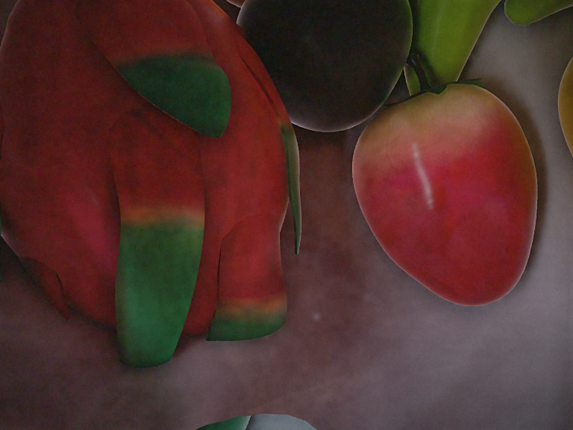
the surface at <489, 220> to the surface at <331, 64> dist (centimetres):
6.8
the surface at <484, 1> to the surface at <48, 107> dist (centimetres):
15.2
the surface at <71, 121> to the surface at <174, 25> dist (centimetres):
3.5
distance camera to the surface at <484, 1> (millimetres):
214
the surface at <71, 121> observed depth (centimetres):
14.8
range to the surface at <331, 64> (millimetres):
187
